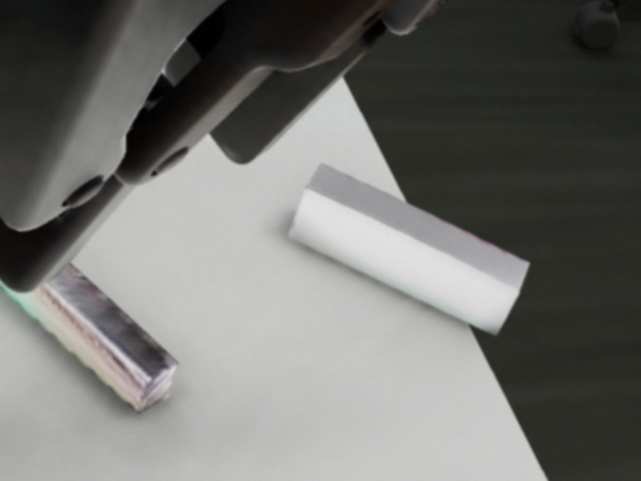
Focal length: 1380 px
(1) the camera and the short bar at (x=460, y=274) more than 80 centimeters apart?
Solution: no
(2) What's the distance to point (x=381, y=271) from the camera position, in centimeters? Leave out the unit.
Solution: 34.5
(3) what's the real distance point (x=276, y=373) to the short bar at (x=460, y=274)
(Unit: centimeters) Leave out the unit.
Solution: 5.5
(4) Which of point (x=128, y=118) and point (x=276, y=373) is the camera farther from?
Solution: point (x=276, y=373)
